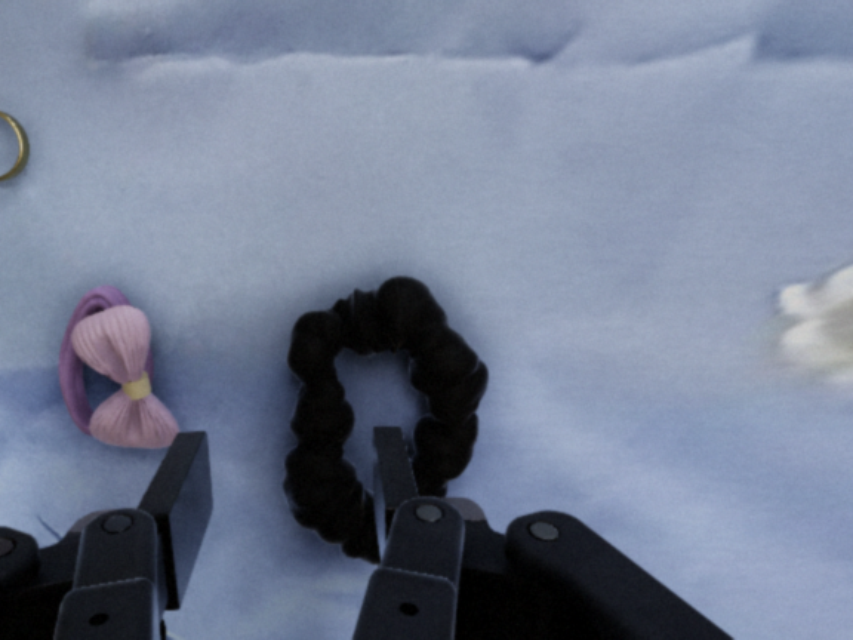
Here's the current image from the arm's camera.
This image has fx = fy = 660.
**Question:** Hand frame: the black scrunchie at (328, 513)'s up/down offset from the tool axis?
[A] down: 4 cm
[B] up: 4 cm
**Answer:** [A]

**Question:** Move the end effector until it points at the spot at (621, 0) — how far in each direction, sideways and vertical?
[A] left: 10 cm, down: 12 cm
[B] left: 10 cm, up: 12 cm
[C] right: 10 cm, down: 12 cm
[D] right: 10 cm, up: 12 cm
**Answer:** [D]

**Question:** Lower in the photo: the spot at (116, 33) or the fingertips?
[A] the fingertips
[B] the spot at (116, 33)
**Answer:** [A]

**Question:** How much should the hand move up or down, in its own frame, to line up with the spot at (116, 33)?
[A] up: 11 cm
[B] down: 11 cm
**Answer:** [A]

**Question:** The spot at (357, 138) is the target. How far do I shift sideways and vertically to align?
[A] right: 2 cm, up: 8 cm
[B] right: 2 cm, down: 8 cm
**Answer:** [A]

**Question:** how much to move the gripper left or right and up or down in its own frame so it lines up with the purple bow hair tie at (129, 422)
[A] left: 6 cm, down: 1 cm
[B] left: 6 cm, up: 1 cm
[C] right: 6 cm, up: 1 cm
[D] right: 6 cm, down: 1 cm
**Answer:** [A]

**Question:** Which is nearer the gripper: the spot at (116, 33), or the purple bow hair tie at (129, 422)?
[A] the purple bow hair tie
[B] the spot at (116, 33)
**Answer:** [A]

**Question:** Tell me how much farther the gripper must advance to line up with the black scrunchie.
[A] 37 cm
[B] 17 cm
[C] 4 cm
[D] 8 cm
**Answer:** [C]

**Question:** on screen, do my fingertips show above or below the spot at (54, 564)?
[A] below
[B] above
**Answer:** [B]

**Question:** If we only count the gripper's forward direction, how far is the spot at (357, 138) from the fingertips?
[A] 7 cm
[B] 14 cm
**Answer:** [A]

